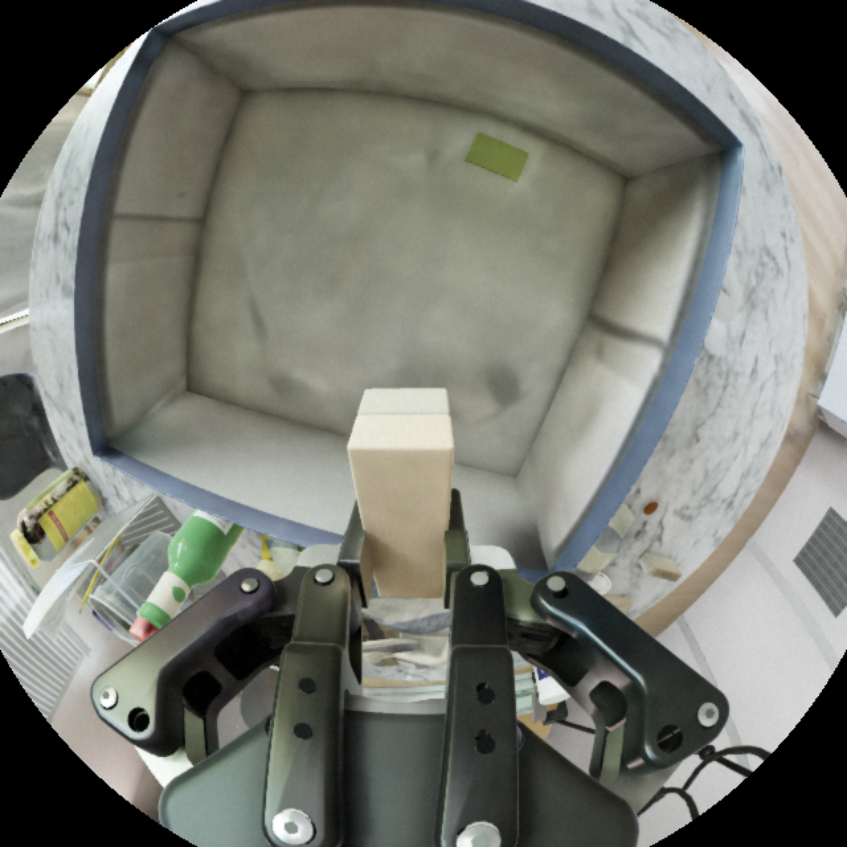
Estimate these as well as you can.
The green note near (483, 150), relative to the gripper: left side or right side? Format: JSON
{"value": "right"}
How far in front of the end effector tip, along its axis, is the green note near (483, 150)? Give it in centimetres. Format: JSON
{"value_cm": 12.5}
